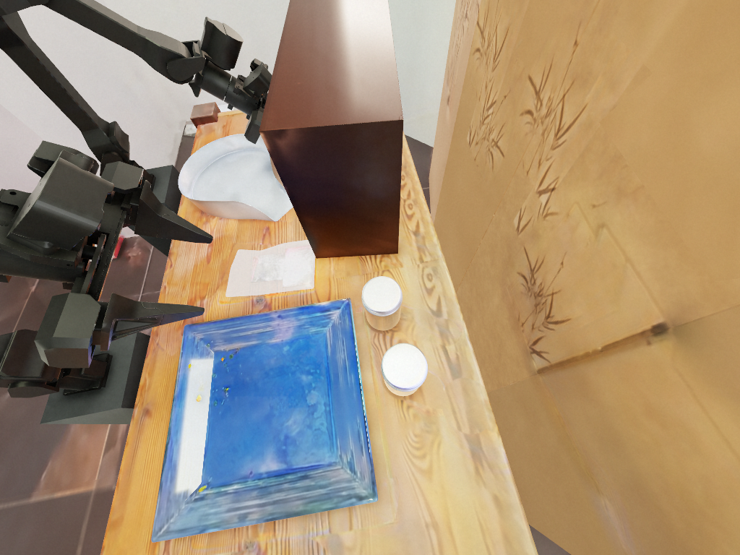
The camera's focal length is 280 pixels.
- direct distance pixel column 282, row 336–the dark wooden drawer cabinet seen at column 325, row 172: 298 mm
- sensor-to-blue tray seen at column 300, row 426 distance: 452 mm
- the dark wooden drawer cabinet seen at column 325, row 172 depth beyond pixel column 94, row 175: 195 mm
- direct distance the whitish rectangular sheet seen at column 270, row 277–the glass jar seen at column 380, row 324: 255 mm
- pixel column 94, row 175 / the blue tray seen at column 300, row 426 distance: 406 mm
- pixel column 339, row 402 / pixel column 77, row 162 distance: 414 mm
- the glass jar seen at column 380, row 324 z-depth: 489 mm
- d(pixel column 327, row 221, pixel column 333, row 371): 260 mm
